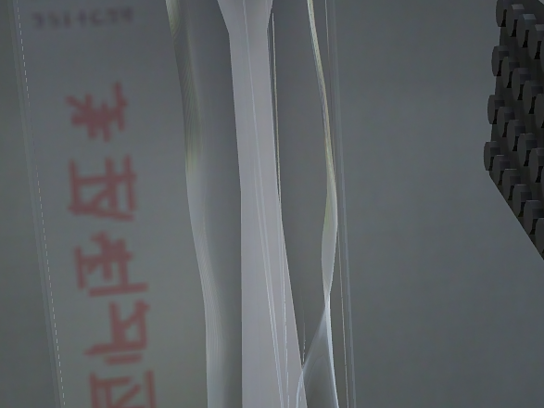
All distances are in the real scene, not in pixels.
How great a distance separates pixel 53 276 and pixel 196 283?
0.065 ft

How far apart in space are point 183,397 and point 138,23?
5.3cm

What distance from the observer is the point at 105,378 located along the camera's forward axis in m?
0.157

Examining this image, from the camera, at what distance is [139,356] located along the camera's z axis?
15.7 centimetres

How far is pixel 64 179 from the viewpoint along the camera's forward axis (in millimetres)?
150

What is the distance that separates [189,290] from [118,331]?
12 millimetres

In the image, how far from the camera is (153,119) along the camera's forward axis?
0.151m

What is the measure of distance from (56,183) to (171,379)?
33 mm

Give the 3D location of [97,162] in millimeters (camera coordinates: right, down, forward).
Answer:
(-24, -6, 151)

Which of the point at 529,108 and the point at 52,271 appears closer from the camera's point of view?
the point at 529,108

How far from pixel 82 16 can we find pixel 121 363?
4.9cm

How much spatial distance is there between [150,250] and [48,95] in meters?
0.026

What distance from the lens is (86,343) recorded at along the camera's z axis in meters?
0.155

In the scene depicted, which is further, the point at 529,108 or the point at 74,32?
the point at 74,32

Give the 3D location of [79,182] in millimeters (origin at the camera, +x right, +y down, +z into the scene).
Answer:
(-26, -3, 151)

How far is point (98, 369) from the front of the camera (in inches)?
6.16

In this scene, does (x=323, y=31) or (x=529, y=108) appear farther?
(x=323, y=31)

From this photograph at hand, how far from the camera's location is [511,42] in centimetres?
11.3

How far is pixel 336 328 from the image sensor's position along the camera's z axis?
161 mm

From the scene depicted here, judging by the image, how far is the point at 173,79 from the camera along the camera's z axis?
15.0 centimetres

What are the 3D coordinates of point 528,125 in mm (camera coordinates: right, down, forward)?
(24, -7, 107)
